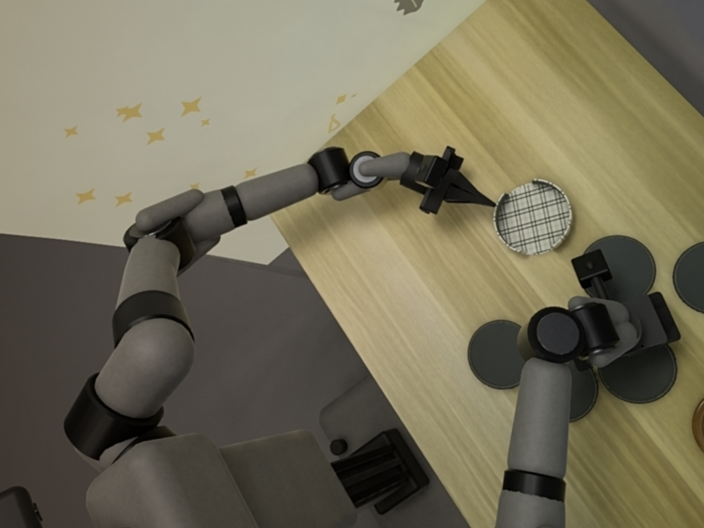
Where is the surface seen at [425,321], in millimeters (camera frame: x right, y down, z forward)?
(121, 94, 1060)

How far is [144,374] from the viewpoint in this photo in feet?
2.272

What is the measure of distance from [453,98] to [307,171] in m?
0.292

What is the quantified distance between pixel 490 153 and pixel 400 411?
17.46 inches

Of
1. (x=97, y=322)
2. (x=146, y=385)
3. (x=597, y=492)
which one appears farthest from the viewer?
(x=97, y=322)

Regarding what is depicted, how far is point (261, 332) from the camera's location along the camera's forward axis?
80.94 inches

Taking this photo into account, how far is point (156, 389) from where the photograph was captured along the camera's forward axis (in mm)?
706

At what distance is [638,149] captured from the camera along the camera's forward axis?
95.5 centimetres

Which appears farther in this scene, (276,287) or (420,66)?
(276,287)

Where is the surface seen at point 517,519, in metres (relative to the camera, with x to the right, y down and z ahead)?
(0.166, 0.256, 0.650)

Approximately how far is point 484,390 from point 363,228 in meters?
0.340

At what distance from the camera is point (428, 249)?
107.3 centimetres

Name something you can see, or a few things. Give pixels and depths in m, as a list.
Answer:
- plaid coaster box (534, 207): 1.005 m

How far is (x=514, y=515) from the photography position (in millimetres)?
653

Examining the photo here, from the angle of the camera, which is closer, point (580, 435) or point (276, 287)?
point (580, 435)

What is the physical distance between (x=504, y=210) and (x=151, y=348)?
1.940 feet

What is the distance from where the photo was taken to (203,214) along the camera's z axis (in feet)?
3.140

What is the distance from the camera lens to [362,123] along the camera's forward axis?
3.786 feet
